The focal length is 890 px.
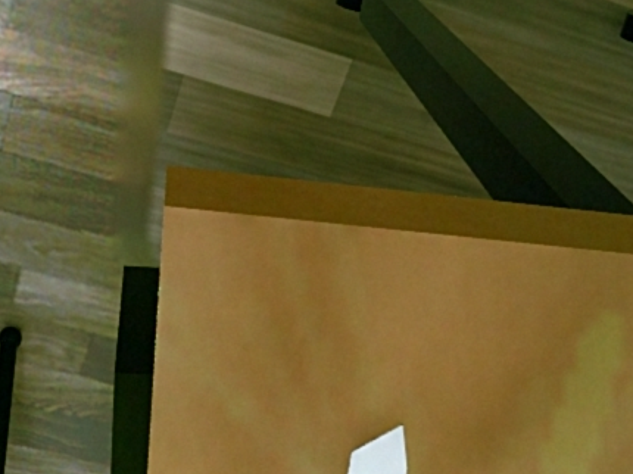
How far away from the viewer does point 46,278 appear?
1.018 meters

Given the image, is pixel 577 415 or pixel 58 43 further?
pixel 58 43

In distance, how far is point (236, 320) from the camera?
0.550 feet

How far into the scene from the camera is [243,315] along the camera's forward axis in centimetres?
16.7

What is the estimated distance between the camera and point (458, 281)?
0.557ft

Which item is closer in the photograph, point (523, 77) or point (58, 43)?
point (58, 43)

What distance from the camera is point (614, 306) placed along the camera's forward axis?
17.7cm

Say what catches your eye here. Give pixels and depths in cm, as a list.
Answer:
- white paper scrap (384,465): 18.5 cm

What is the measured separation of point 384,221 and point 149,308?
79 millimetres

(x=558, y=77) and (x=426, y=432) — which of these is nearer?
(x=426, y=432)

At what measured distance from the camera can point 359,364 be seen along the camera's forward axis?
17.6cm

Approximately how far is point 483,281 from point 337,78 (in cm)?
80.9

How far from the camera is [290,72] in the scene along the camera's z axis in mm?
949

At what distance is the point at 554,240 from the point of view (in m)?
0.171

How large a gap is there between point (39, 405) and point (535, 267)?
1.031 m

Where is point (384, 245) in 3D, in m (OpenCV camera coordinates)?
(0.012, 0.002, 0.164)

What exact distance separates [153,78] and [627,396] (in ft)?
2.633

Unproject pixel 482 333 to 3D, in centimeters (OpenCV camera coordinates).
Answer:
(3.2, 1.9, 17.6)
